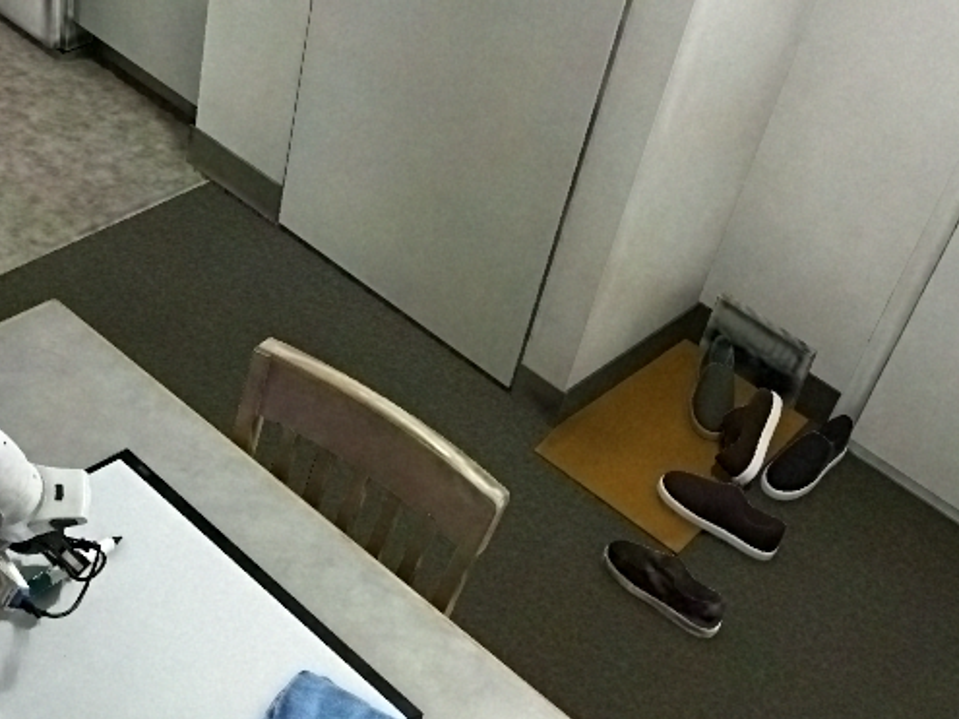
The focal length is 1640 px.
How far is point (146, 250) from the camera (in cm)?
381.6
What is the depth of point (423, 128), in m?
3.49
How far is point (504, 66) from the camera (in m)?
3.26
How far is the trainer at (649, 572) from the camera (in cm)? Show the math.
Physical size ≈ 27.2 cm
Edges: (608, 546), (720, 618)
Apparent size = √((720 − 608)² + (618 − 546)²) = 133 px
Distance from the camera = focal length × physical size ÷ apparent size = 1640 × 27.2 ÷ 133 = 335.4 cm
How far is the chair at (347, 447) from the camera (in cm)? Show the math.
Physical size ≈ 42.2 cm
Edges: (248, 366), (478, 554)
Apparent size = √((478 − 248)² + (554 − 366)²) = 297 px
Distance from the camera = focal length × physical size ÷ apparent size = 1640 × 42.2 ÷ 297 = 233.0 cm
